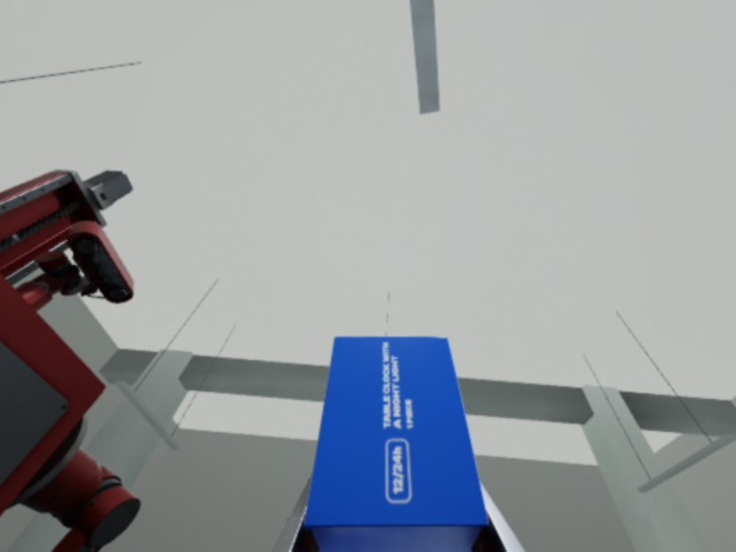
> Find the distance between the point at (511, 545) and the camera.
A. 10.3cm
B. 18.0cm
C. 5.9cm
A.
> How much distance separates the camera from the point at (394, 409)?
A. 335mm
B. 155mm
B.
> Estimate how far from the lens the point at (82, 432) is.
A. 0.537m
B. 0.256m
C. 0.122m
A.
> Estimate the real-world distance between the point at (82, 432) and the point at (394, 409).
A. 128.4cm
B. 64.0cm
B.
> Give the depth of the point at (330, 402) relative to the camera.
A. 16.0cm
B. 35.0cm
A.
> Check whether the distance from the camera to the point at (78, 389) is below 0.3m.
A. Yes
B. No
B.
